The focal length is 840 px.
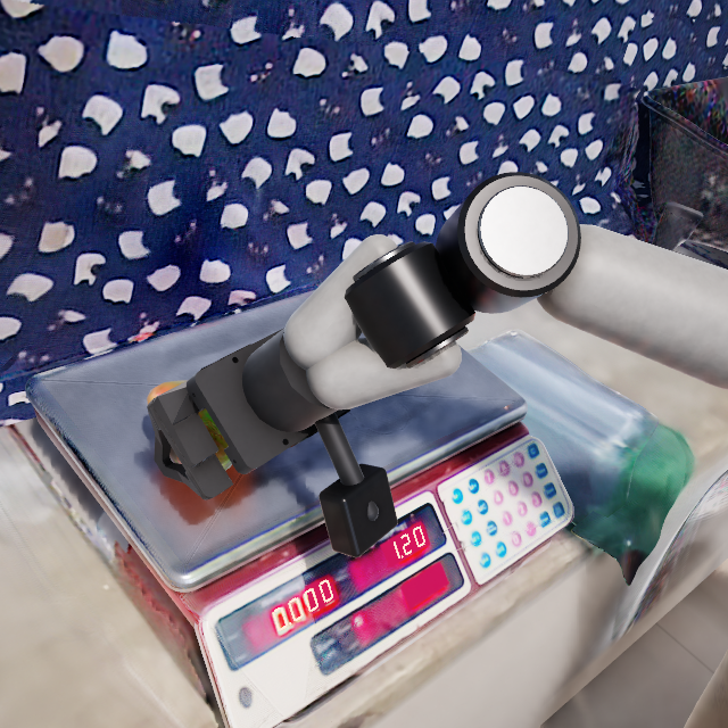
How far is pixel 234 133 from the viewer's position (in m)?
0.765

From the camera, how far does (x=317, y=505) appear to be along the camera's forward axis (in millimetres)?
592

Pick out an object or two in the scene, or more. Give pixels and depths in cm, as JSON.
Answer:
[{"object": "green plastic wrapper", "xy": [633, 521], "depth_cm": 77.2}]

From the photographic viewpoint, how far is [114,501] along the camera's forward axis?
1.865 feet

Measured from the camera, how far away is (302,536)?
59.0cm

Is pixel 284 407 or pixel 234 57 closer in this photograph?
pixel 284 407

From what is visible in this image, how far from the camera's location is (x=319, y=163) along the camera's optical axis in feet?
2.847

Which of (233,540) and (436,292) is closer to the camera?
(436,292)

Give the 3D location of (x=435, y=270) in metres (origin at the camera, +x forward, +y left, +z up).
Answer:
(0.439, -0.037, 0.049)

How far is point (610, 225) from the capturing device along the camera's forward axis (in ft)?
4.008

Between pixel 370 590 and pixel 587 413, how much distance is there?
376mm

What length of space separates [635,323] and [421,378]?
11.4cm

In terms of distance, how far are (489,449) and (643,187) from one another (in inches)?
31.85

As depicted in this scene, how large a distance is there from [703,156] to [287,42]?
2.085ft

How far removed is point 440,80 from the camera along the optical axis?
2.990 ft

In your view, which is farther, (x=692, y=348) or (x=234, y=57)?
(x=234, y=57)

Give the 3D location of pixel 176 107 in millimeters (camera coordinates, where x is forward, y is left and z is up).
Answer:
(708, 157, 215)

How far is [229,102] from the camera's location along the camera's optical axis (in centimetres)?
74.1
